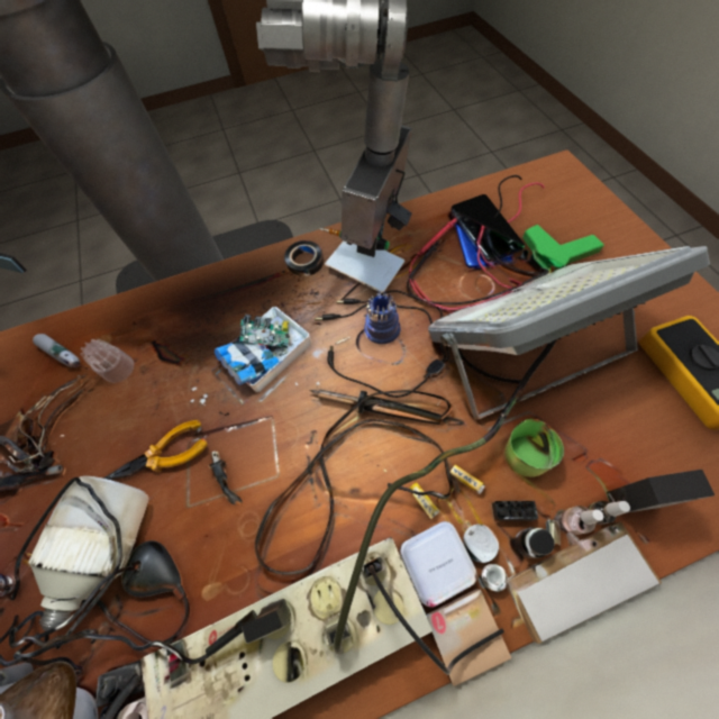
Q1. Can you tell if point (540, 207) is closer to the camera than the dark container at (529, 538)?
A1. no

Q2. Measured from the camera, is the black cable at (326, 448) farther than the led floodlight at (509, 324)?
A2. yes

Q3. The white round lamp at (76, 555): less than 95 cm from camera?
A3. yes

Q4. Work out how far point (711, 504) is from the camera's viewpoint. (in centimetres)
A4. approx. 48.2 cm

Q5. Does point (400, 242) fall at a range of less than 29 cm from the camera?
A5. no

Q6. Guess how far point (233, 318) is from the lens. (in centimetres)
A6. approx. 65.4 cm

